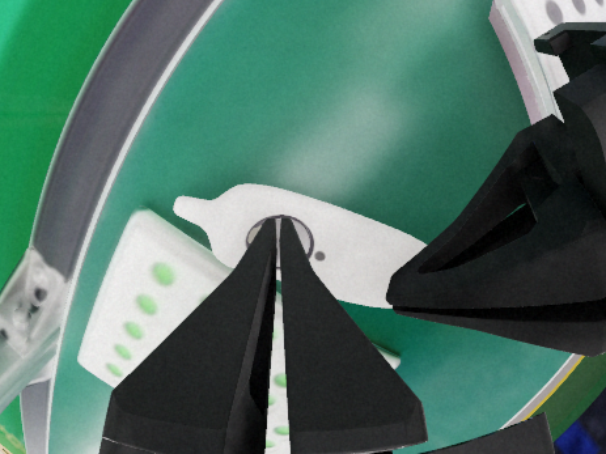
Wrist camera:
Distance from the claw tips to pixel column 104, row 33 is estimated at 13.6 cm.
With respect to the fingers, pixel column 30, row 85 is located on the left.
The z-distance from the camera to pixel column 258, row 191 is 10.9 cm.
